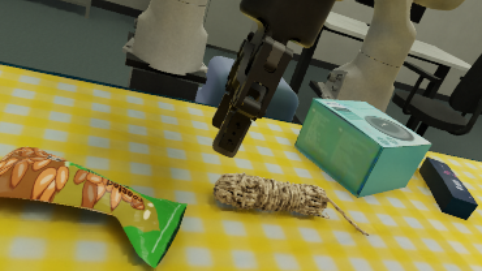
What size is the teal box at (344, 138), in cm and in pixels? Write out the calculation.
Actual size ≈ 22.5 cm
Endpoints: (306, 115), (409, 179)
Size in pixels = √((409 − 306)² + (179 − 115)²) = 121 px
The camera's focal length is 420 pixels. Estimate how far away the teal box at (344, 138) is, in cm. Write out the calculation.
Distance = focal length × actual size / size in pixels = 420 × 22.5 / 121 = 78.1 cm
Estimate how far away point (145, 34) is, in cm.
85.9
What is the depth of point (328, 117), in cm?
70.7
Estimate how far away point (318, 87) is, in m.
1.144
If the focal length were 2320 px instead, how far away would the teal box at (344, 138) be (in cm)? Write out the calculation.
Distance = focal length × actual size / size in pixels = 2320 × 22.5 / 121 = 431.4 cm
